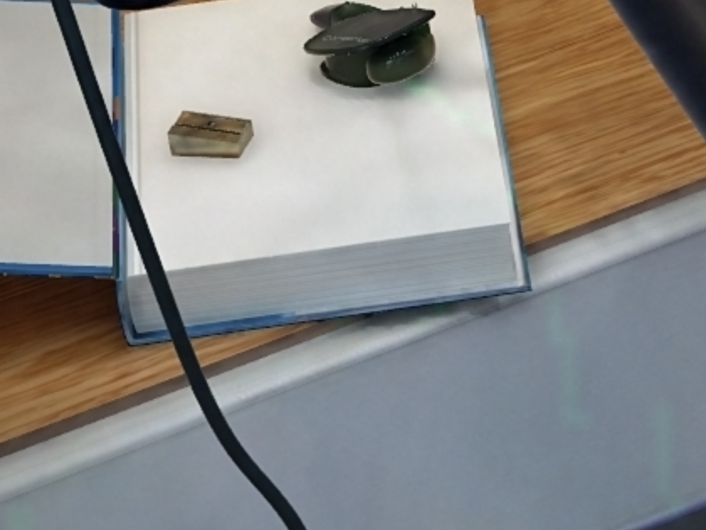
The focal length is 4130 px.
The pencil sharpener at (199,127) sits 1.7 m from the camera.
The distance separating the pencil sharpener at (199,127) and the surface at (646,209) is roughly 0.2 m.
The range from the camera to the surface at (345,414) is 1.6 m.
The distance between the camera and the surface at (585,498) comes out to 1.7 m.
